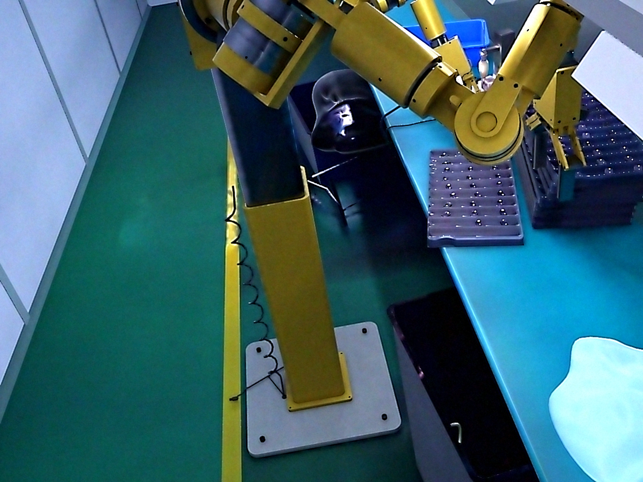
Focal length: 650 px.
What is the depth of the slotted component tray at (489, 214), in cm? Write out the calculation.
Physical size ≈ 18.8 cm
Edge pixels: (428, 197), (517, 196)
Apparent size = √((517 − 428)² + (197 − 196)²) = 89 px
Depth = focal length × physical size / apparent size = 650 × 18.8 / 89 = 137.3 cm
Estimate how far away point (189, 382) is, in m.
2.118
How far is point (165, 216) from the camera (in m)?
2.958
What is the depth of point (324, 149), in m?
2.623
